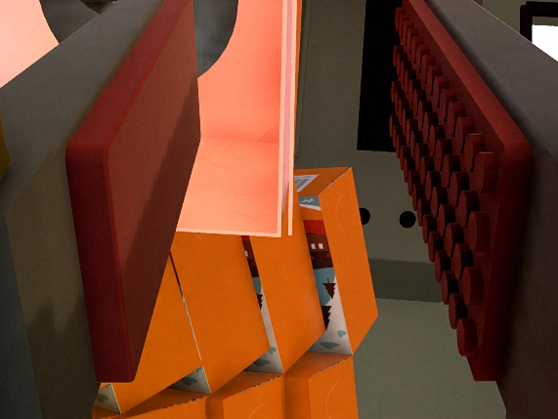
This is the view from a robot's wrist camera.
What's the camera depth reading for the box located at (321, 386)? It's 0.382 meters away.
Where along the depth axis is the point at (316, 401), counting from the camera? Estimated at 0.376 meters.
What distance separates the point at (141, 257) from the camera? It's about 0.069 meters away.
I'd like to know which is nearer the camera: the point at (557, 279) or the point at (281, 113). I'd say the point at (557, 279).
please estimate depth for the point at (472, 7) I'd say 0.092 meters.
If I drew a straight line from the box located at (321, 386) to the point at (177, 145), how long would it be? My estimate is 0.307 meters.
